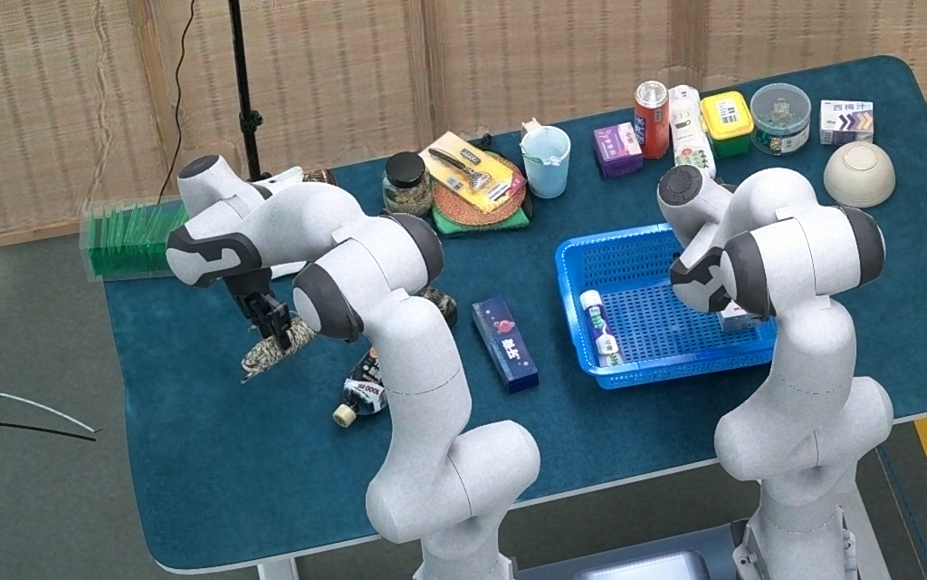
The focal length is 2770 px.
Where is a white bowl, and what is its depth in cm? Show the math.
Pixel: (860, 171)
Edge pixels: (823, 174), (894, 174)
Size in the image = 894 - 823 = 71 px
Actual size ~ 11.5 cm
Distance from the camera = focal length * actual size / size in the image = 2770 * 11.5 / 71 = 448.7 cm
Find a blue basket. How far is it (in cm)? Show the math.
Pixel: (580, 329)
Edge pixels: (654, 224), (679, 377)
Size in the image = sqrt((679 - 654)**2 + (377 - 224)**2) = 155 px
Actual size ~ 25.4 cm
Distance from the camera = focal length * actual size / size in the image = 2770 * 25.4 / 155 = 453.9 cm
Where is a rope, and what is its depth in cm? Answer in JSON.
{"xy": [262, 353], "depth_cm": 427.4}
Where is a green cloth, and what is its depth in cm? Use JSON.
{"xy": [454, 230], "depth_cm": 453.3}
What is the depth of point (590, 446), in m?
4.298
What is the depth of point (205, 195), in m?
4.105
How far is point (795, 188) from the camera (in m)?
3.694
